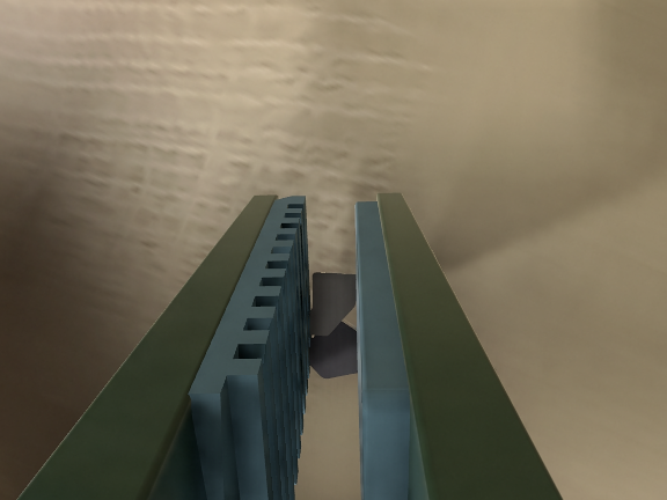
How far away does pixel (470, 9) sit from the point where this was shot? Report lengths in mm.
101 mm

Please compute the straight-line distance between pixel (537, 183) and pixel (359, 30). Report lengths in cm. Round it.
4 cm

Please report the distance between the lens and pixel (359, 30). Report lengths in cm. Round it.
10 cm

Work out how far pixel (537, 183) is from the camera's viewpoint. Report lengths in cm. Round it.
10 cm

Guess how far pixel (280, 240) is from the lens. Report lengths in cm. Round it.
6 cm

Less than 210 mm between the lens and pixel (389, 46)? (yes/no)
yes

